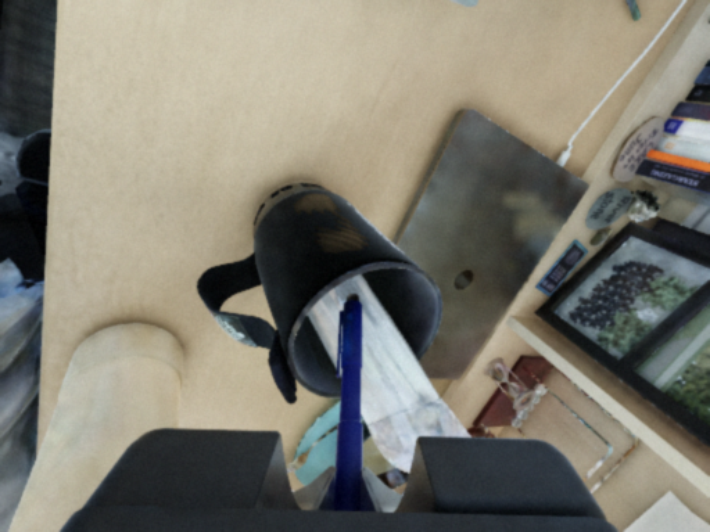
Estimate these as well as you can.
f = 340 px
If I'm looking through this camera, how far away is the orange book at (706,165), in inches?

16.2 inches.

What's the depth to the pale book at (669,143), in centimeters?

45.2 centimeters.

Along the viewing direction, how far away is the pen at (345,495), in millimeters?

132 millimeters.

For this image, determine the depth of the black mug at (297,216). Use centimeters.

24.5 centimeters.

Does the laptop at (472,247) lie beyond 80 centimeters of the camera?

No.

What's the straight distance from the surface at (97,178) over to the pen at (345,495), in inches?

11.2 inches.

